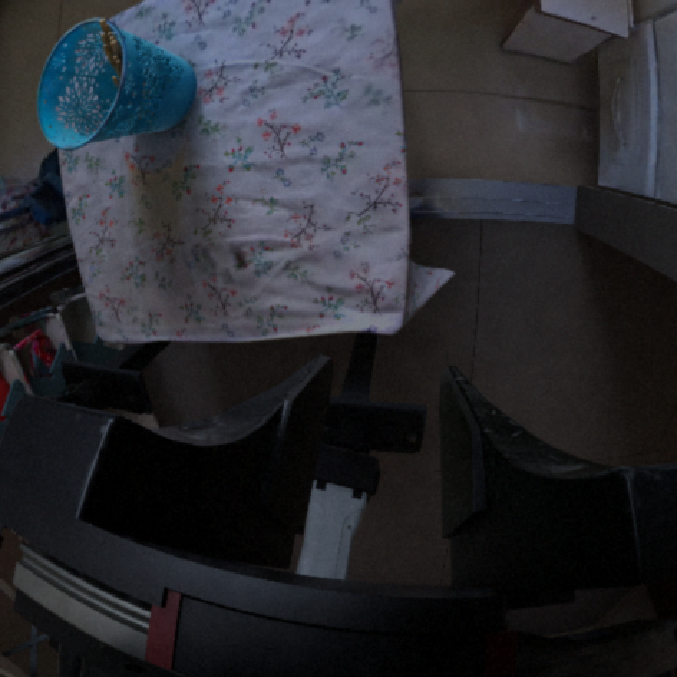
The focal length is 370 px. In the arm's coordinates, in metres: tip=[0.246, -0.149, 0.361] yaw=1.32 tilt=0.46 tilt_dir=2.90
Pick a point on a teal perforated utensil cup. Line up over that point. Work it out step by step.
Teal perforated utensil cup: pixel (147, 56)
Where the gripper would land: (398, 227)
Offset right in the picture: about -0.241 m
Offset up in the picture: about 0.189 m
Picture right, in the arm's axes = (cos(yaw), sin(yaw)) = (cos(1.32), sin(1.32)) = (0.248, 0.969)
Picture up, in the arm's axes = (-sin(yaw), cos(yaw)) = (-0.969, 0.248)
Move = offset right * picture right + offset up * picture up = -0.241 * (0.248, 0.969) + 0.189 * (-0.969, 0.248) = (-0.243, -0.187) m
Target = tip + move = (0.246, -0.149) + (-0.243, -0.187) = (0.003, -0.336) m
Length of the move = sqrt((-0.243)^2 + (-0.187)^2) = 0.307 m
Already lined up (within 0.02 m)? 0.307 >= 0.02, so no
